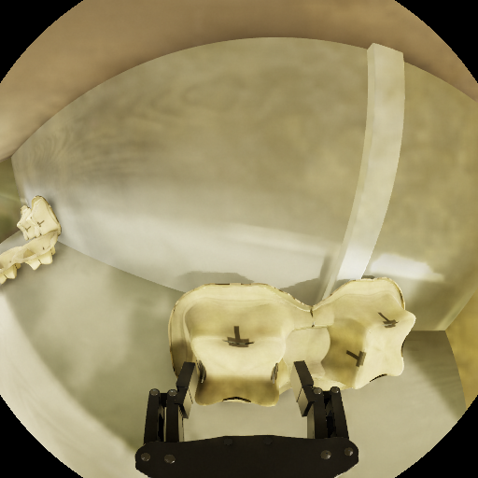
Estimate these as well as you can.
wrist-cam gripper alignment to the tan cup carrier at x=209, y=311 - 1.0in to the left, 1.2in up
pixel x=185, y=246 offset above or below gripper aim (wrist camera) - 2.3in up
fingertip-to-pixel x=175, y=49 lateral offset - 2.3in to the left
